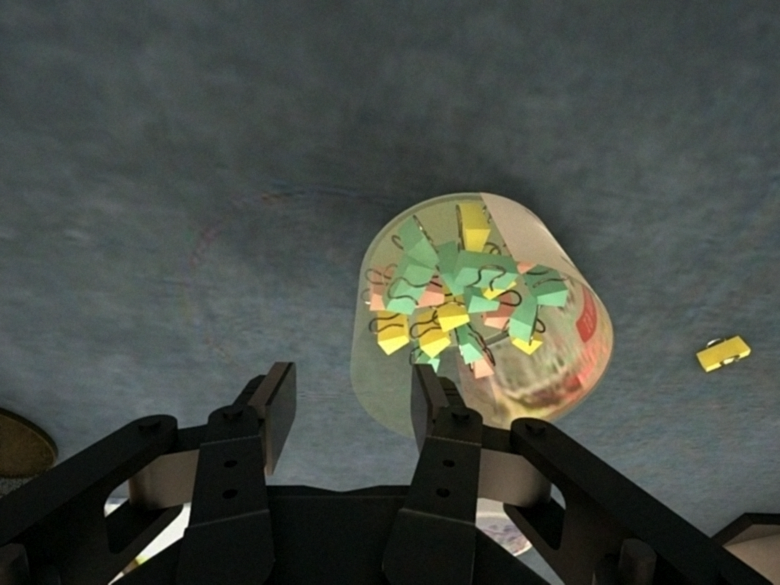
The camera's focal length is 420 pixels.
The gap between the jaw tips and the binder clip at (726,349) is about 20 cm.
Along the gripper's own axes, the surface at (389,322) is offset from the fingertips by 2 cm right, 1 cm up and 4 cm forward.
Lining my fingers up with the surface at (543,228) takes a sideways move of 7 cm right.
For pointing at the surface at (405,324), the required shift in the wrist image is up.
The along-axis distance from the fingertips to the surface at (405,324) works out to 4 cm.
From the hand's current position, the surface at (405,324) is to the right.
